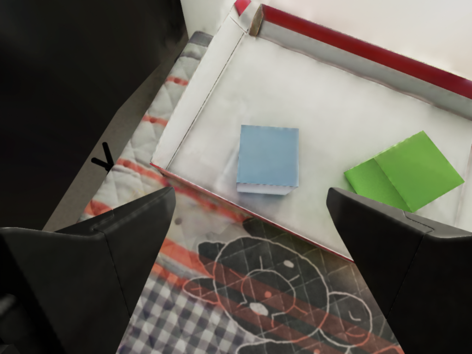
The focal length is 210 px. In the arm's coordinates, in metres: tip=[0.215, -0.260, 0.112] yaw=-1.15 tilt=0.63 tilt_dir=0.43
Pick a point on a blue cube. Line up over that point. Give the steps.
Blue cube: pixel (279, 156)
Spot straight below the gripper: (245, 209)
Gap right in the picture ≈ 0.034 m
Gap up in the picture ≈ 0.051 m
Picture right, in the arm's axes = (cos(yaw), sin(yaw)) = (cos(-1.15), sin(-1.15)) = (0.408, -0.913)
Picture up, in the arm's axes = (-sin(yaw), cos(yaw)) = (0.913, 0.408)
Move = gap right · picture right + gap up · picture up = 0.034 · (0.408, -0.913) + 0.051 · (0.913, 0.408) = (0.060, -0.010) m
Target = tip + move = (0.215, -0.260) + (0.060, -0.010) = (0.275, -0.270) m
Distance to move = √(0.060² + (-0.010)²) = 0.061 m
Already lined up (within 0.02 m)? 0.061 ≥ 0.02, so no
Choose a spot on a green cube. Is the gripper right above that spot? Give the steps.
Green cube: pixel (391, 180)
Spot straight below the gripper: (245, 209)
Gap right in the picture ≈ 0.136 m
Gap up in the picture ≈ 0.026 m
Picture right, in the arm's axes = (cos(yaw), sin(yaw)) = (cos(-1.15), sin(-1.15)) = (0.408, -0.913)
Picture up, in the arm's axes = (-sin(yaw), cos(yaw)) = (0.913, 0.408)
Move = gap right · picture right + gap up · picture up = 0.136 · (0.408, -0.913) + 0.026 · (0.913, 0.408) = (0.079, -0.114) m
Target = tip + move = (0.215, -0.260) + (0.079, -0.114) = (0.294, -0.374) m
Distance to move = √(0.079² + (-0.114)²) = 0.139 m
Lined up (within 0.02 m)? 0.139 ≥ 0.02, so no
